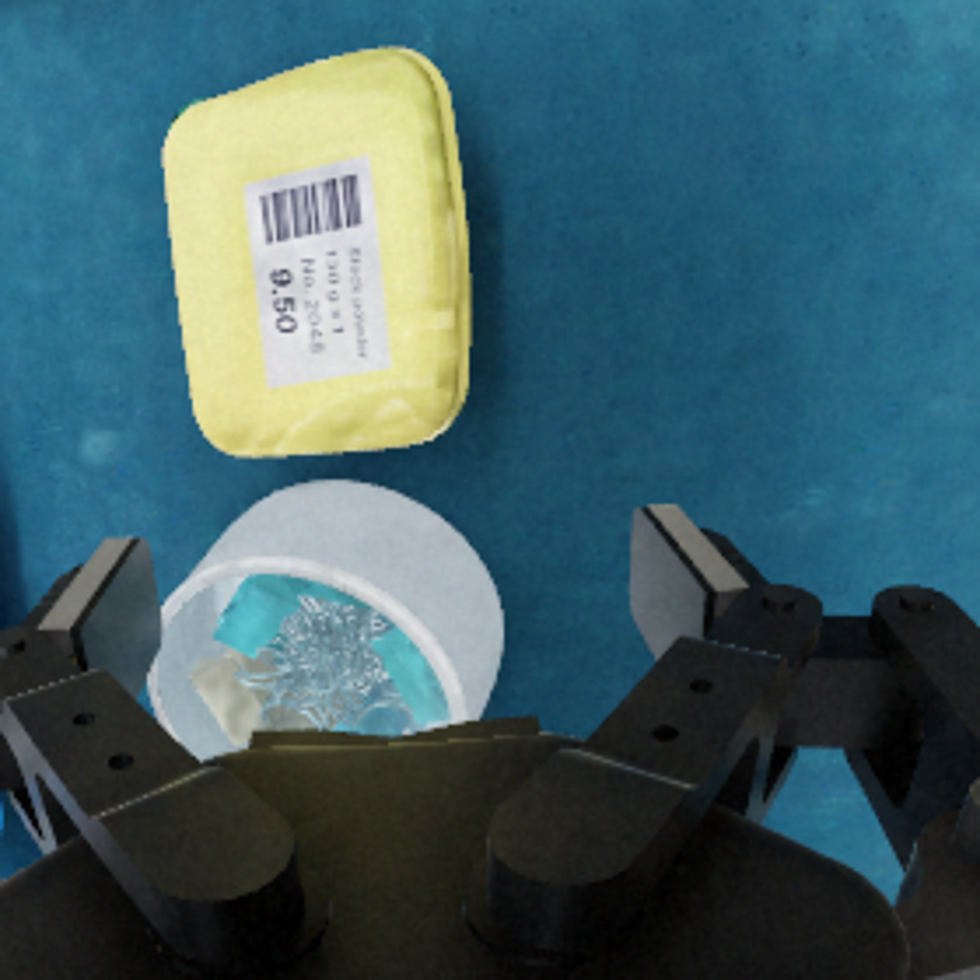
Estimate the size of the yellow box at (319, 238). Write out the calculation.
Actual size ≈ 9.3 cm
Edge pixels: (300, 66), (343, 451)
Size in pixels = √((343 − 300)² + (451 − 66)²) = 387 px
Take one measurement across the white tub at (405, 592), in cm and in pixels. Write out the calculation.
Actual size ≈ 9.1 cm
Edge pixels: (245, 513), (503, 640)
Size in pixels = √((503 − 245)² + (640 − 513)²) = 288 px
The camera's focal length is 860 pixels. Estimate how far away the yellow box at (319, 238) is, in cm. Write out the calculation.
Depth = focal length × actual size ÷ size in pixels = 860 × 9.3 ÷ 387 = 20.7 cm
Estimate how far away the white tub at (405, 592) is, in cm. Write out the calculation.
Depth = focal length × actual size ÷ size in pixels = 860 × 9.1 ÷ 288 = 27.2 cm
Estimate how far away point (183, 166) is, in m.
0.205
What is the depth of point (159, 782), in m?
0.068
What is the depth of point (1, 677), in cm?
9.5
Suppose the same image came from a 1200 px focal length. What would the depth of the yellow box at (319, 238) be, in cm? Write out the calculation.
Depth = focal length × actual size ÷ size in pixels = 1200 × 9.3 ÷ 387 = 28.8 cm
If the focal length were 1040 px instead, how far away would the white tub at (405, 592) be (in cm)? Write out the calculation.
Depth = focal length × actual size ÷ size in pixels = 1040 × 9.1 ÷ 288 = 32.9 cm
